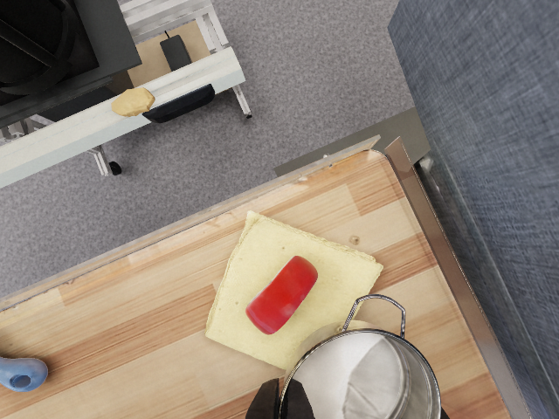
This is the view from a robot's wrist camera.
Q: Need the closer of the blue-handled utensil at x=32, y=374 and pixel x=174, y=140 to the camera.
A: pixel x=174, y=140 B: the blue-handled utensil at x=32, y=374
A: B
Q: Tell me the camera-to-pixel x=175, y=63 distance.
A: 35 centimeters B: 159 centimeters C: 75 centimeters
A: C
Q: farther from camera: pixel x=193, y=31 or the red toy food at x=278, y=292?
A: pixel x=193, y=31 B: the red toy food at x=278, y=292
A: A
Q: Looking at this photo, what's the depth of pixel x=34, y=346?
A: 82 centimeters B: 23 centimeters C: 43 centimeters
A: B
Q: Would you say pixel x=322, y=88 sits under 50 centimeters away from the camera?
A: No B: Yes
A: A
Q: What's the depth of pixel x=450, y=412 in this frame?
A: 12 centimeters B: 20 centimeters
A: B
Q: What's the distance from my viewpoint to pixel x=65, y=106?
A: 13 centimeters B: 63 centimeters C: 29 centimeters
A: B
